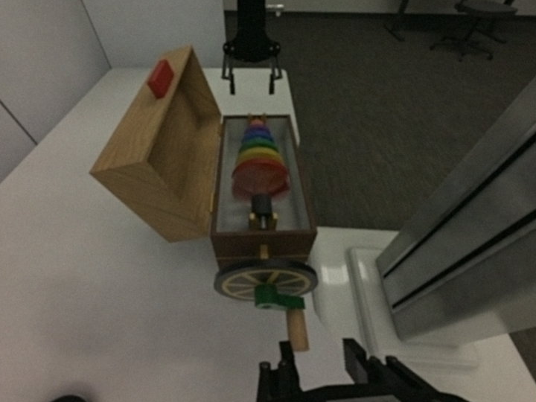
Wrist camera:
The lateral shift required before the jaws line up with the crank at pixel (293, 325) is 0.007 m to the left.
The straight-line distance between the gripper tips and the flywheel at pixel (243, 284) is 0.082 m.
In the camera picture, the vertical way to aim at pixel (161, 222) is up.
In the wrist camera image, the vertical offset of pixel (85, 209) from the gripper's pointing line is 0.110 m up.
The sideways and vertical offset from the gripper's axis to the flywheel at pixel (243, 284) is 0.050 m to the left and 0.031 m up.
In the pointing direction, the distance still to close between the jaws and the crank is 0.053 m.
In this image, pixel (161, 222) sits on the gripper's left.
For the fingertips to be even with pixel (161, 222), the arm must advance 0.030 m.
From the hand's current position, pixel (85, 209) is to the left.
